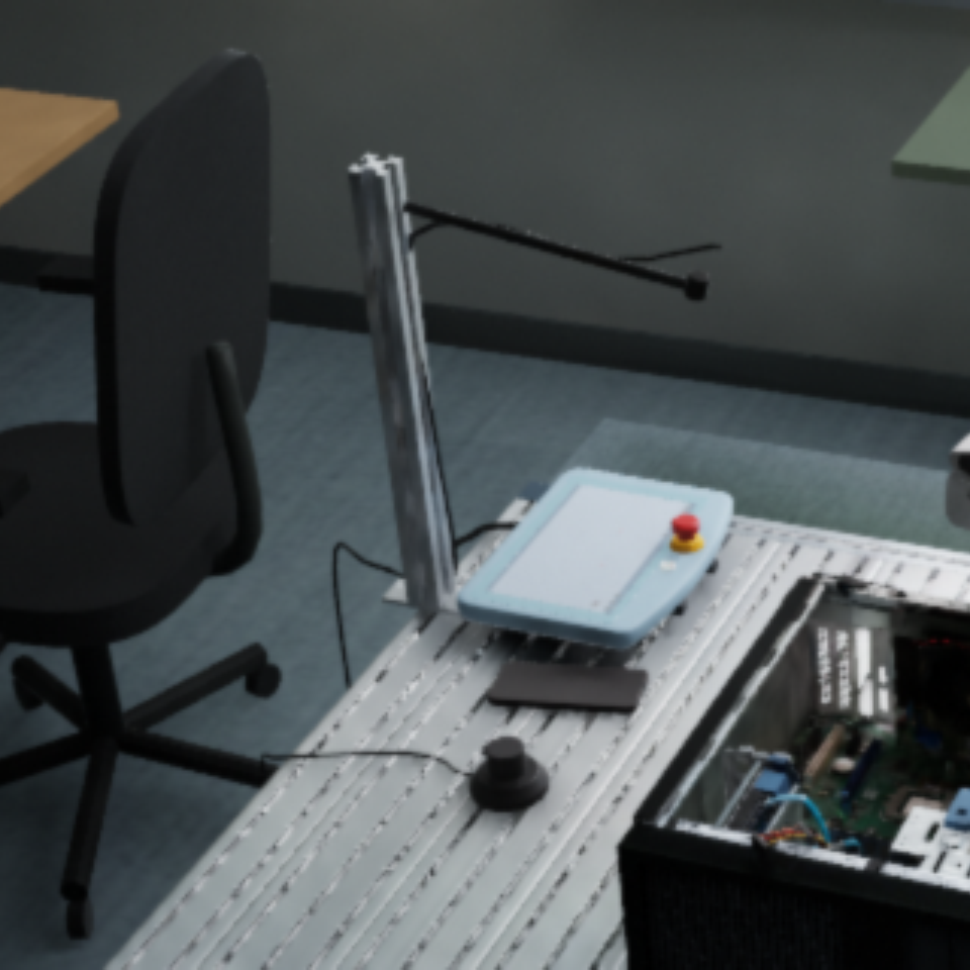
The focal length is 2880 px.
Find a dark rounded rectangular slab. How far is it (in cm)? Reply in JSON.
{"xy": [516, 689], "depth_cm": 290.1}
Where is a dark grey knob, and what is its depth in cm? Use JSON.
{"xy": [504, 789], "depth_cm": 273.7}
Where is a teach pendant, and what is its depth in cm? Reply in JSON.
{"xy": [583, 589], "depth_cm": 298.6}
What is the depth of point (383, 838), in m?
2.719
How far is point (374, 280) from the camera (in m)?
2.856
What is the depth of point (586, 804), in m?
2.746
